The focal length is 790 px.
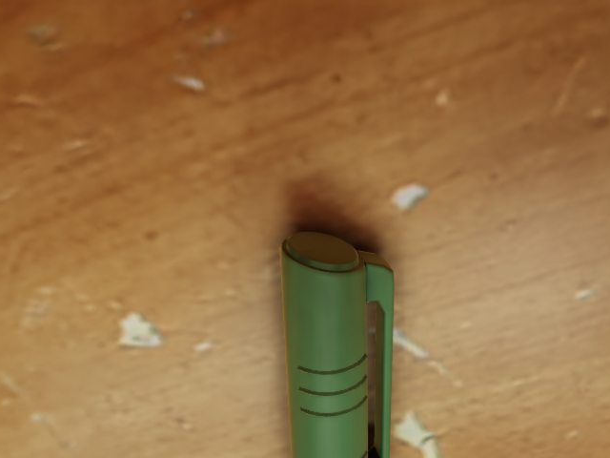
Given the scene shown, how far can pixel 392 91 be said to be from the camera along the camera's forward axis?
11.2cm

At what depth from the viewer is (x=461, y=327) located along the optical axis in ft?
0.426

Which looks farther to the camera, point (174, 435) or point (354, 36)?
point (174, 435)

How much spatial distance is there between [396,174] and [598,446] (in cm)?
6.5

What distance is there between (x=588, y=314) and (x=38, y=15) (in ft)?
0.313

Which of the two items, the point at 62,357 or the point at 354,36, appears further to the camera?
the point at 62,357

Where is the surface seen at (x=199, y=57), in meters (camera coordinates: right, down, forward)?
(-0.015, -0.024, 0.111)

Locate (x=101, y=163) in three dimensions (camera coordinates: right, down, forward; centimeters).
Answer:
(-3.1, -1.0, 11.8)

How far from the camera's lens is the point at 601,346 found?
131mm

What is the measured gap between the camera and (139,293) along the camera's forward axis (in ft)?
0.421

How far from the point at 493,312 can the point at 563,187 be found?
0.024 m

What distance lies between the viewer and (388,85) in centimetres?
11.2

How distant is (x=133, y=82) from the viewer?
0.369 feet

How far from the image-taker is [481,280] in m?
0.126

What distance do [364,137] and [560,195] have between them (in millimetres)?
31

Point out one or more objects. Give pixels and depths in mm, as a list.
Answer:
- dark green pen cap (315, 406): 122 mm

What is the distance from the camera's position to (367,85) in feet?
0.367
